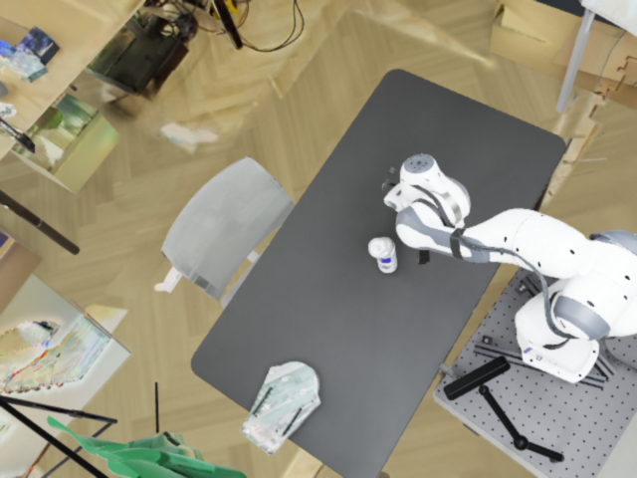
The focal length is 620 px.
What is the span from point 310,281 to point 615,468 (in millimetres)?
1020

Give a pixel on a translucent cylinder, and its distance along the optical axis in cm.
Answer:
[379,247], 180.8 cm

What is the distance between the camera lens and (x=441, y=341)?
1.891 m

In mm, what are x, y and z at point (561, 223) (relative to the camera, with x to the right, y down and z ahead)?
(452, -29, 1158)

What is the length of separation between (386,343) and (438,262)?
0.307 metres

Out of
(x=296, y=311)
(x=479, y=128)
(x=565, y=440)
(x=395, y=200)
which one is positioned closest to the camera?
(x=395, y=200)

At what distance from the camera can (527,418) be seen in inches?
69.12

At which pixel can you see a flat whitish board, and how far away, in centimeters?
(279,413), 187.0 centimeters

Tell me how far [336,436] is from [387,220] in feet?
2.308

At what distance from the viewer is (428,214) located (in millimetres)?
1362

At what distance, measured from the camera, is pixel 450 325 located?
6.246ft

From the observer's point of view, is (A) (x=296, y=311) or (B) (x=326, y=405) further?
(A) (x=296, y=311)

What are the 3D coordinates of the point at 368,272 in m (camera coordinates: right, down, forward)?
(0.162, 0.107, 2.009)

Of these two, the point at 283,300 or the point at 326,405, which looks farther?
the point at 283,300

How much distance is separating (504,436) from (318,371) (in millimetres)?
564

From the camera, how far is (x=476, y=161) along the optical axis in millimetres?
2089

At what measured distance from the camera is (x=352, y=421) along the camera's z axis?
184.7cm

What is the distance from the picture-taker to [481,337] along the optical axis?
73.14 inches

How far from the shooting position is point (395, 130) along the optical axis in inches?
85.97
